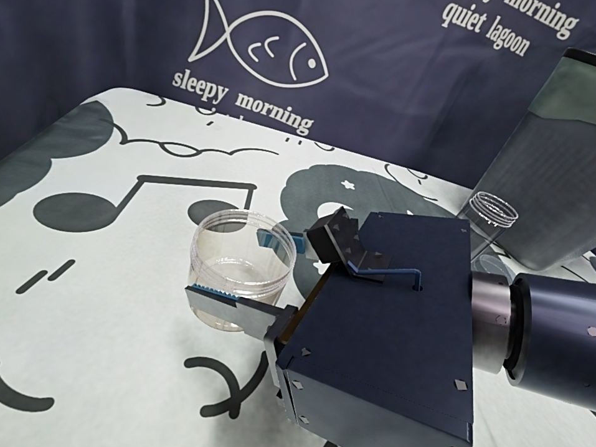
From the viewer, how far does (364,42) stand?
481 mm

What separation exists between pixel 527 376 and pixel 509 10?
1.948ft

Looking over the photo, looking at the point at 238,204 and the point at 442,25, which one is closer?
the point at 238,204

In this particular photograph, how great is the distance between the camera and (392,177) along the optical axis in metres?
0.586

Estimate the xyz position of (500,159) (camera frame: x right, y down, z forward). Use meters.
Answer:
(0.348, -0.111, 0.489)

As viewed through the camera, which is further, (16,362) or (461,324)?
(16,362)

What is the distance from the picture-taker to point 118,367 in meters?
0.192

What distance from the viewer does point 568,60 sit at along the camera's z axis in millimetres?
397

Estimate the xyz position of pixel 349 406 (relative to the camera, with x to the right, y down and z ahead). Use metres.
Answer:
(0.020, 0.071, 0.109)

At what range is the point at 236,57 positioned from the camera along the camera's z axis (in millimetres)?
490

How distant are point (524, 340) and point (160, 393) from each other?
217mm

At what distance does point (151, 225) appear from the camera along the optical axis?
293 mm

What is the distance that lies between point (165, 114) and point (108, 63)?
141mm

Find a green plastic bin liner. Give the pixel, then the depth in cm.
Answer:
(578, 82), 38.9 cm

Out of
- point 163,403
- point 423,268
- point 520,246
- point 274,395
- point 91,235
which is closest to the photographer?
point 423,268

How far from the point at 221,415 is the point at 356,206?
0.340m

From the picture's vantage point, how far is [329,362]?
118 mm

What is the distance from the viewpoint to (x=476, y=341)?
0.440ft
